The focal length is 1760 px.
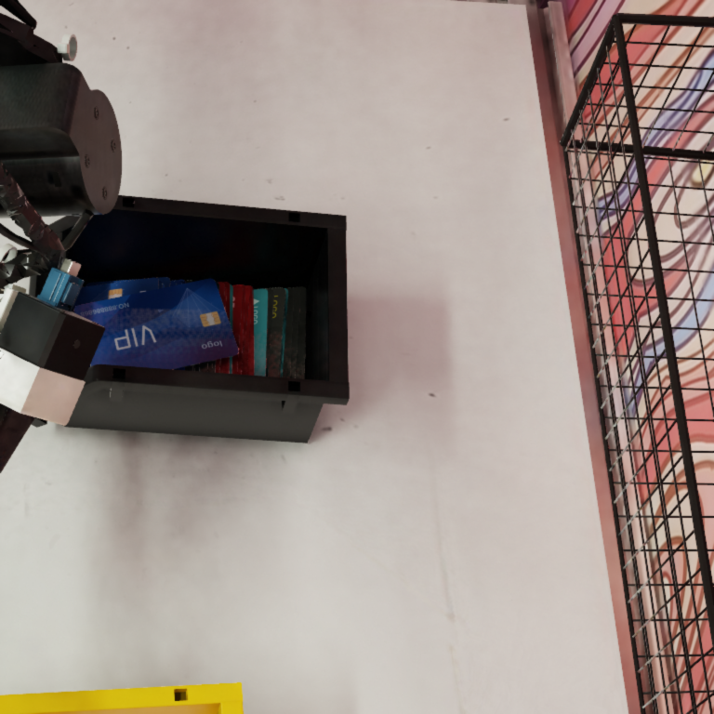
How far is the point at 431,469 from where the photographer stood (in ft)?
3.422

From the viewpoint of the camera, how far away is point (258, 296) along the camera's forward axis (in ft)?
3.439

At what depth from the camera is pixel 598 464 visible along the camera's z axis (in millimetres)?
1083

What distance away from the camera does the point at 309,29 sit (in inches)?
46.60

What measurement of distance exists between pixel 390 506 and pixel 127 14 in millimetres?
382

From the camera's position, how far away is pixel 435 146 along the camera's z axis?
3.796ft

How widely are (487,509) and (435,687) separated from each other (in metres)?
0.116

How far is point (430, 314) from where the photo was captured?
1094mm

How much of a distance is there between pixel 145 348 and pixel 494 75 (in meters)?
0.337

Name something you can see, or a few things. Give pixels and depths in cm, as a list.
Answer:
- black wire basket (676, 387): 56.7 cm

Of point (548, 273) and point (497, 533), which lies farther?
point (548, 273)

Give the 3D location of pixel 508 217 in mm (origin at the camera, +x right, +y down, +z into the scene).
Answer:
(98, -91, 1141)

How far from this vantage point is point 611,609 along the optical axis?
1022mm

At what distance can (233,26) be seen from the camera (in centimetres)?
117.3

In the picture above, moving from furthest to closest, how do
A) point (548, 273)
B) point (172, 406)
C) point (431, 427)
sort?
point (548, 273) > point (431, 427) > point (172, 406)

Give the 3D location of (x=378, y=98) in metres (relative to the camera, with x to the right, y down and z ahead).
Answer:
(0.015, -0.172, 1.167)

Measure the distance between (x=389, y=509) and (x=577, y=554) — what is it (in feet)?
0.378

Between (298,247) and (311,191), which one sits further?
(311,191)
